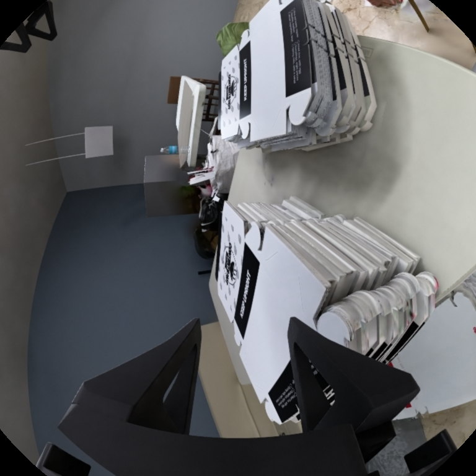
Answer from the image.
<question>What left/right and up/down correction puts the point at (279, 411) dead ahead of the jaws? Roughly is fine.</question>
<answer>0.05 m right and 0.20 m down</answer>
<question>Forward gap along the gripper's axis between gripper tips and the point at (333, 229)? Roughly is fine.</question>
<answer>0.13 m</answer>
<question>How much approach distance remains between the fingertips and the flattened cardboard box located at (260, 299)? Roughly is fine.</question>
<answer>0.13 m</answer>
<question>What lateral and vertical jog brings the TCP onto the line toward the point at (333, 229)? Roughly is fine.</question>
<answer>0.11 m right and 0.02 m up</answer>
